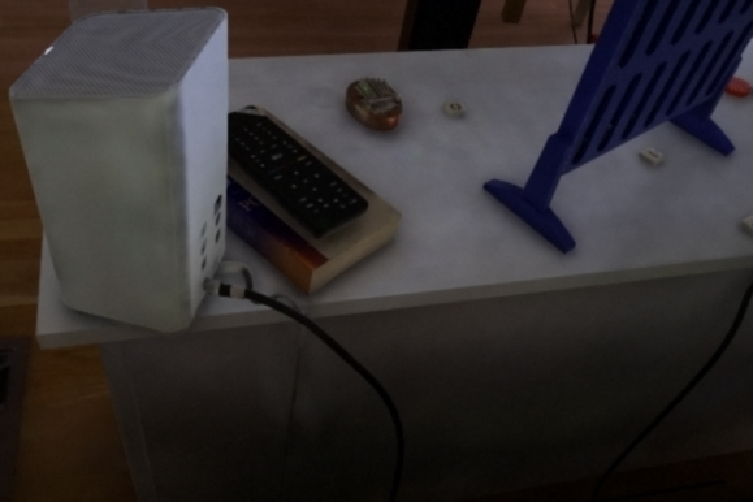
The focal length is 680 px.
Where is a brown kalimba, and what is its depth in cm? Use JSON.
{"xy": [385, 111], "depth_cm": 68.8}
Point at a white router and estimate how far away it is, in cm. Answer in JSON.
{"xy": [161, 210], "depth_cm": 40.5}
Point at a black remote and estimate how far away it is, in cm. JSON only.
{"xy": [298, 195], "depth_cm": 54.2}
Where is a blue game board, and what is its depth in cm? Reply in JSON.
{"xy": [654, 57], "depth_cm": 54.7}
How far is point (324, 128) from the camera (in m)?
0.692
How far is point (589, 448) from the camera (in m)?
0.921
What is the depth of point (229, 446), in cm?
70.8
